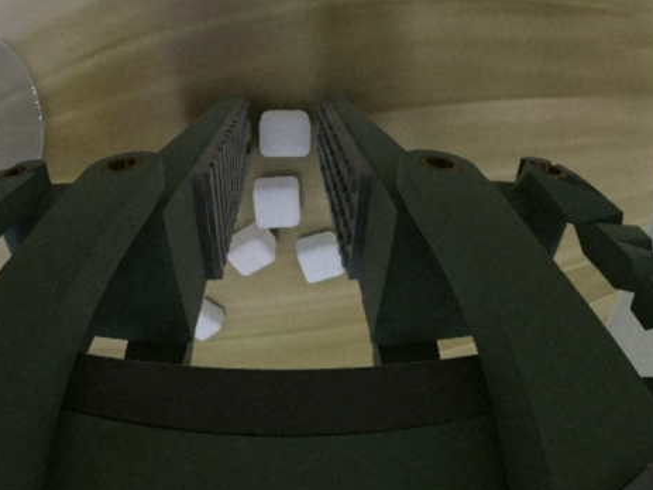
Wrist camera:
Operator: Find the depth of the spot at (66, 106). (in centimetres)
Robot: 10.2 centimeters
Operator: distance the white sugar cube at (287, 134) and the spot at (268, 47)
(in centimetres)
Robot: 3.2 centimeters
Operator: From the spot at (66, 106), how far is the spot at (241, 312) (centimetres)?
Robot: 12.2 centimeters
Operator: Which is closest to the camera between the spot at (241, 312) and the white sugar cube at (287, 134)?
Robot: The white sugar cube at (287, 134)
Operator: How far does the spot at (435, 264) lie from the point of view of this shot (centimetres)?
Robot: 4.7 centimeters
